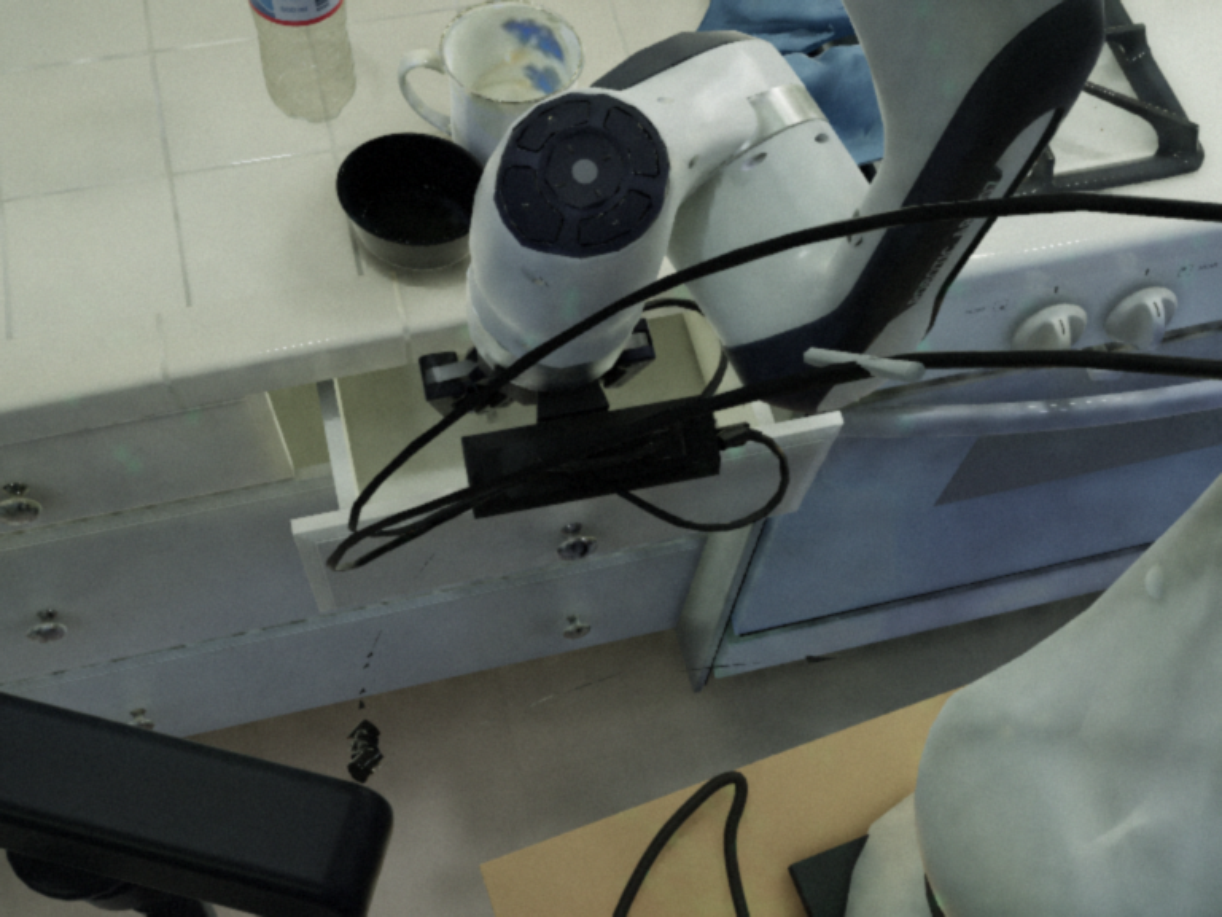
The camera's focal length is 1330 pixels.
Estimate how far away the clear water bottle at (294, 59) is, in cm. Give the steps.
Real size: about 6.2 cm
Endpoints: (261, 64), (353, 52)
Size in the image = sqrt((353 - 261)^2 + (64 - 52)^2) = 93 px
Distance = focal length * real size / size in the image = 1330 * 6.2 / 93 = 88.7 cm
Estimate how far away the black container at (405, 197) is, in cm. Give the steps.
Real size: about 8.8 cm
Endpoints: (394, 265), (417, 133)
Size in the image = sqrt((417 - 394)^2 + (265 - 133)^2) = 134 px
Distance = focal length * real size / size in the image = 1330 * 8.8 / 134 = 87.3 cm
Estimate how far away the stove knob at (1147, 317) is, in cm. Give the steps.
Real size: about 3.8 cm
Endpoints: (1117, 302), (1164, 326)
Size in the image = sqrt((1164 - 1117)^2 + (326 - 302)^2) = 53 px
Distance = focal length * real size / size in the image = 1330 * 3.8 / 53 = 95.4 cm
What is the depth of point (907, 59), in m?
0.43
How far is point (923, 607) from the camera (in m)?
1.53
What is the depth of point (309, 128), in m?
0.92
